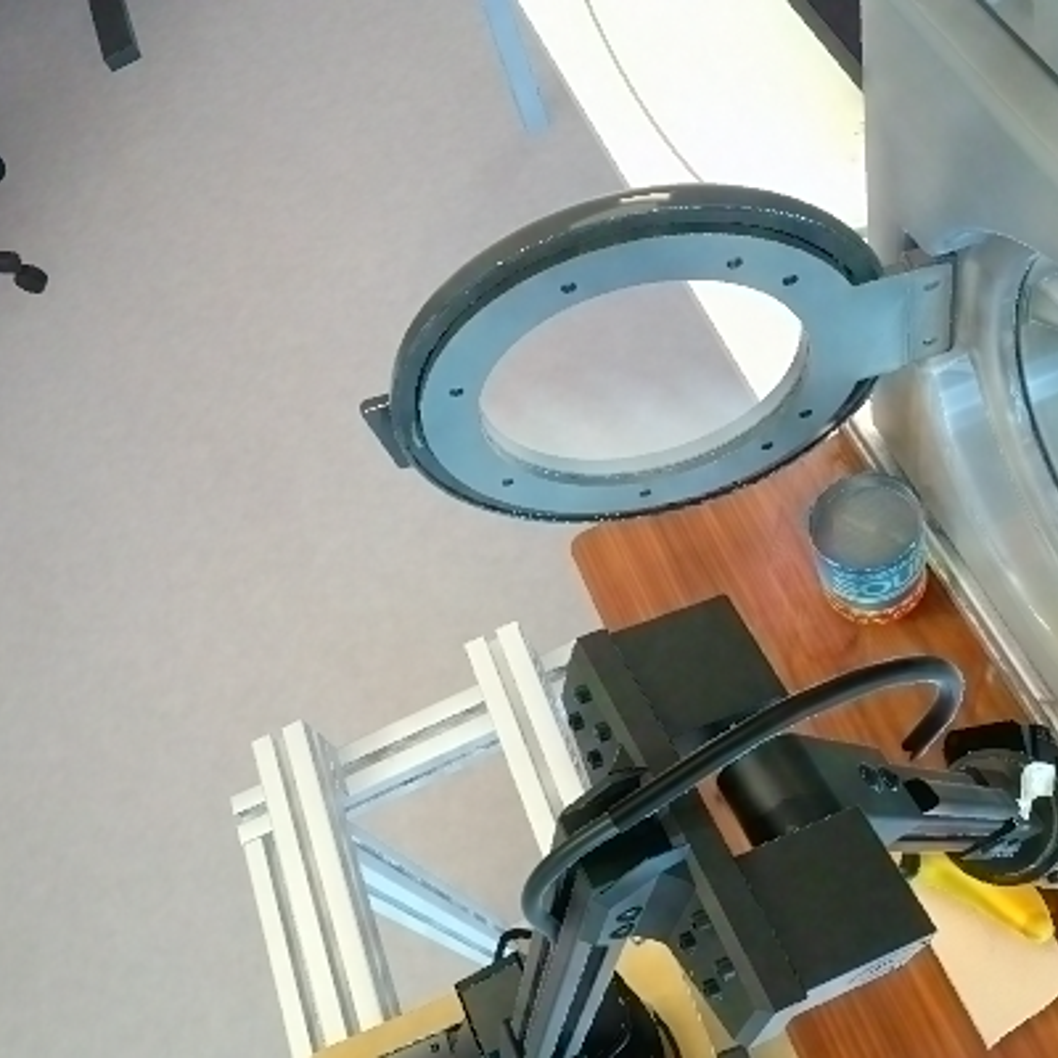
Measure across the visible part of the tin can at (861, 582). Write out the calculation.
True size ≈ 5.9 cm
Edge pixels: (822, 588), (925, 573)
Size in pixels = √((925 - 822)² + (588 - 573)²) = 104 px
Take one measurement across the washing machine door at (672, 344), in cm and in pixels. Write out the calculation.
True size ≈ 27.3 cm
Edge pixels: (365, 421), (909, 285)
Size in pixels = √((909 - 365)² + (421 - 285)²) = 561 px
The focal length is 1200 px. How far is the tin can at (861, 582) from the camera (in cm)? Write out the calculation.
Distance from the camera = focal length × true size / size in pixels = 1200 × 5.9 / 104 = 68.1 cm
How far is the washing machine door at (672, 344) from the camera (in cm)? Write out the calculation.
Distance from the camera = focal length × true size / size in pixels = 1200 × 27.3 / 561 = 58.4 cm
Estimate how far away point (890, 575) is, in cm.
68.2
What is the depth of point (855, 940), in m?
0.278
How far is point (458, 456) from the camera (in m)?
0.631
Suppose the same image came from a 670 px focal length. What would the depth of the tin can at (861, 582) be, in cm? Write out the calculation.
Distance from the camera = focal length × true size / size in pixels = 670 × 5.9 / 104 = 38.0 cm
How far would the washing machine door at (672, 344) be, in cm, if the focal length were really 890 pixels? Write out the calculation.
Distance from the camera = focal length × true size / size in pixels = 890 × 27.3 / 561 = 43.3 cm
